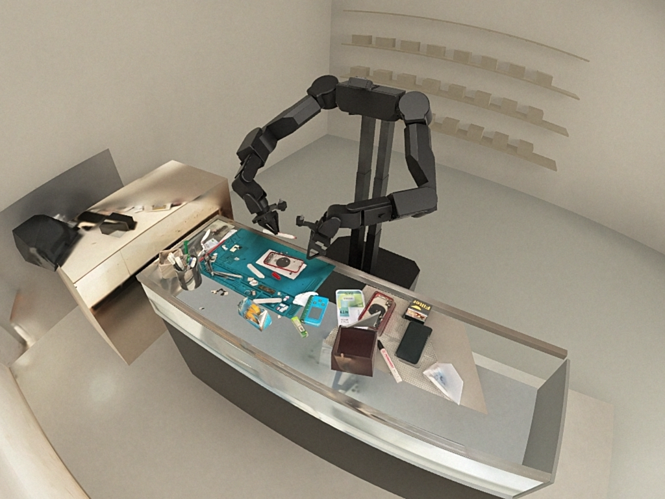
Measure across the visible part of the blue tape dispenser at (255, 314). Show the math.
Actual size ≈ 12.0 cm
Edge pixels: (239, 302), (269, 325)
Apparent size = √((269 − 239)² + (325 − 302)²) = 38 px
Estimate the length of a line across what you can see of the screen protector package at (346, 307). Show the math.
Actual size ≈ 9.3 cm
Edge pixels: (337, 308), (364, 306)
Apparent size = √((364 − 337)² + (308 − 306)²) = 27 px
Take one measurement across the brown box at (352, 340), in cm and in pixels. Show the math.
Actual size ≈ 11.9 cm
Edge pixels: (335, 338), (377, 344)
Apparent size = √((377 − 335)² + (344 − 338)²) = 42 px
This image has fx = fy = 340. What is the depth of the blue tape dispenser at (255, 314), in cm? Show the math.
Distance = focal length × actual size / apparent size = 340 × 12.0 / 38 = 107.4 cm
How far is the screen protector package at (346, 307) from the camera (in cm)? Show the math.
Distance = focal length × actual size / apparent size = 340 × 9.3 / 27 = 117.1 cm
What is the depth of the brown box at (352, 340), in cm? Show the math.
Distance = focal length × actual size / apparent size = 340 × 11.9 / 42 = 96.3 cm
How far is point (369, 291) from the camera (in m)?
1.174
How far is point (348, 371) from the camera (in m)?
0.917
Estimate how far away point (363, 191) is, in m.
1.647
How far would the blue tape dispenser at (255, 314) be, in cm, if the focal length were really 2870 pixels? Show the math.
Distance = focal length × actual size / apparent size = 2870 × 12.0 / 38 = 906.3 cm
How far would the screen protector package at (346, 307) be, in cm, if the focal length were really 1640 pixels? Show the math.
Distance = focal length × actual size / apparent size = 1640 × 9.3 / 27 = 564.9 cm
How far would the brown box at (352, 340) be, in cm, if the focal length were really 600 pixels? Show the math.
Distance = focal length × actual size / apparent size = 600 × 11.9 / 42 = 170.0 cm
